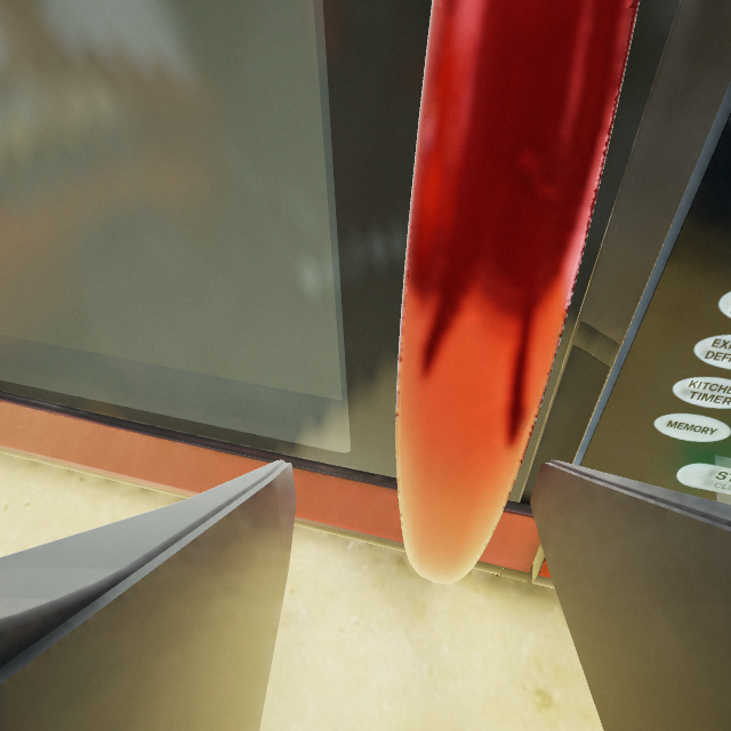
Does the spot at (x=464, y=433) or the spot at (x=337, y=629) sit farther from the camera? spot at (x=337, y=629)
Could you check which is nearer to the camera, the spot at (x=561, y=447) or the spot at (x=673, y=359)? spot at (x=673, y=359)
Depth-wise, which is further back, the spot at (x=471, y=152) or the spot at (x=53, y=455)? spot at (x=53, y=455)
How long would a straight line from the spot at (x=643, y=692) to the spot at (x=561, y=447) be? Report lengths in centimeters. 10.1
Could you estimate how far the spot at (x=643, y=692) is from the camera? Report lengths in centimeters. 6.4
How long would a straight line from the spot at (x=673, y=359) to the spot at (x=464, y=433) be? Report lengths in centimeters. 6.5
